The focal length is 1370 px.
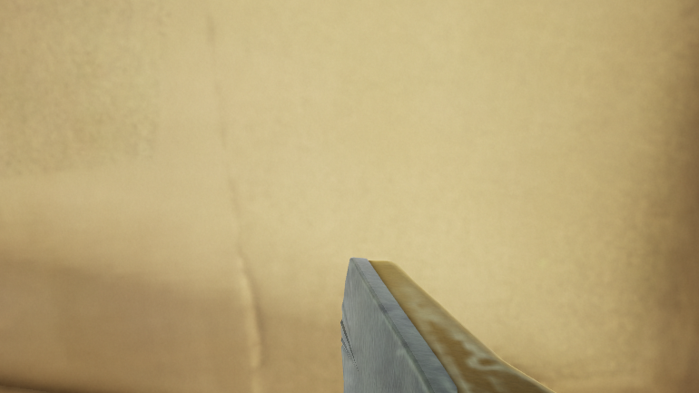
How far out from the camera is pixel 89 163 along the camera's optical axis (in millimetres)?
276

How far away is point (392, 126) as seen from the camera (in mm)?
261

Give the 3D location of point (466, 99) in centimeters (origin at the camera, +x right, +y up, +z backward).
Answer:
(2.1, 1.8, -25.6)

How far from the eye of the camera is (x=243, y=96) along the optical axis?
0.866ft

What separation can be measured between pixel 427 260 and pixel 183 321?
0.054 m

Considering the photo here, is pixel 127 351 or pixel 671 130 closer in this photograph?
pixel 671 130

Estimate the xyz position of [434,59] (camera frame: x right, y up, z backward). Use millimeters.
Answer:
(16, 25, -254)

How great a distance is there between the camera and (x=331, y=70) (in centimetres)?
25.9

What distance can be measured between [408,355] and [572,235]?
15.2cm

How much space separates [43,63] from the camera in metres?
0.269

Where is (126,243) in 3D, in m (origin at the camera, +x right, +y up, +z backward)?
(-0.046, -0.010, -0.281)

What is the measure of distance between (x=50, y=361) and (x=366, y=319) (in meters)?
0.174

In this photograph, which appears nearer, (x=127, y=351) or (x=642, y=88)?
(x=642, y=88)

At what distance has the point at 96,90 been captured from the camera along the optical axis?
10.60 inches

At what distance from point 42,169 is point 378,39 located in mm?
76

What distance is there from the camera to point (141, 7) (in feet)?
0.856

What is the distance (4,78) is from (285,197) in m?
0.061

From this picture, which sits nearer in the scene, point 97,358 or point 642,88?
point 642,88

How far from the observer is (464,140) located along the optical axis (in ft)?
0.849

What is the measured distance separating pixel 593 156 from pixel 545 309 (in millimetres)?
33

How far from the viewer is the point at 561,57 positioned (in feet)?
0.817
